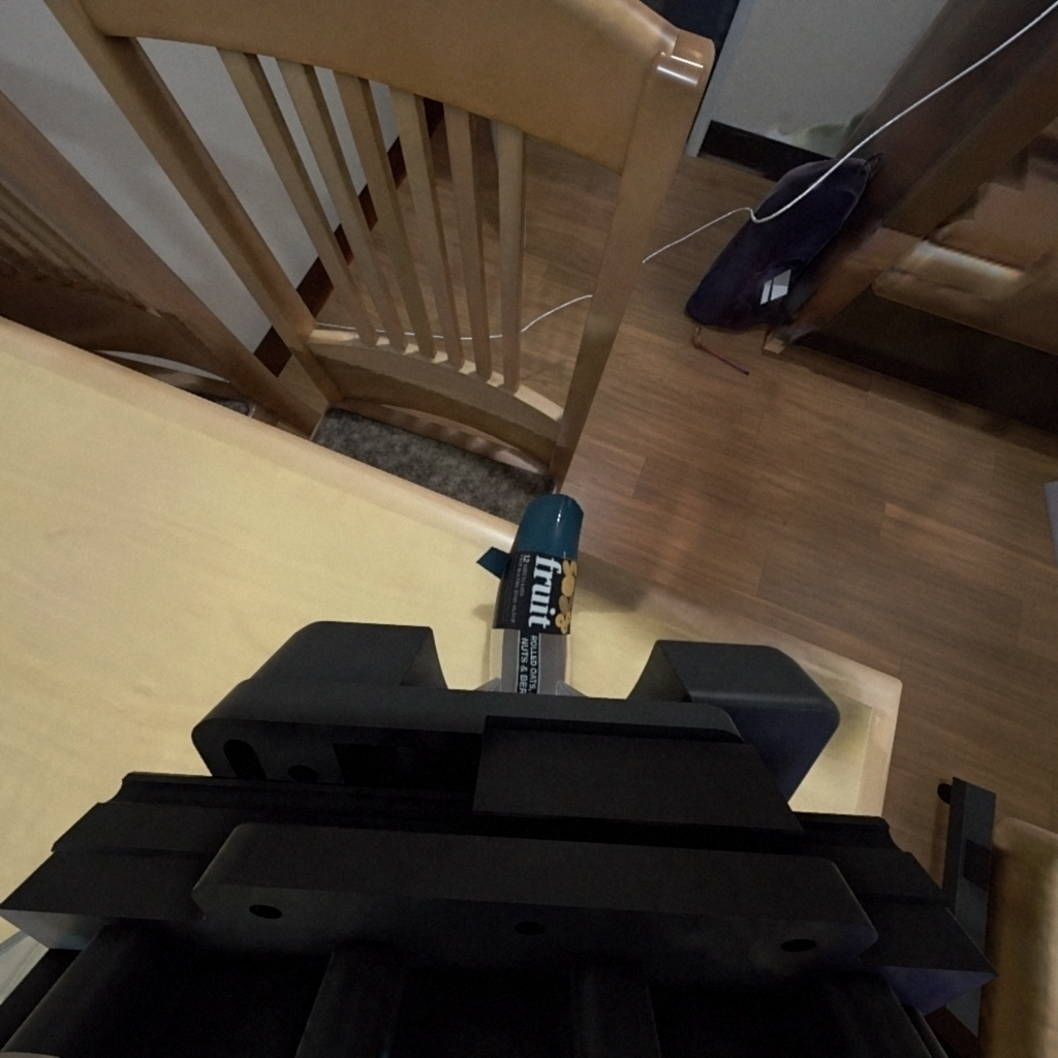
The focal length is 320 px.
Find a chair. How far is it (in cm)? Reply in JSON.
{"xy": [594, 68], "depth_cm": 18.8}
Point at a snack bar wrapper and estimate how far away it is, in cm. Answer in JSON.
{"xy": [516, 660], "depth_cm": 14.1}
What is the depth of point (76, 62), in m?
0.55
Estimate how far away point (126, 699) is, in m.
0.20
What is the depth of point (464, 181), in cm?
27.3
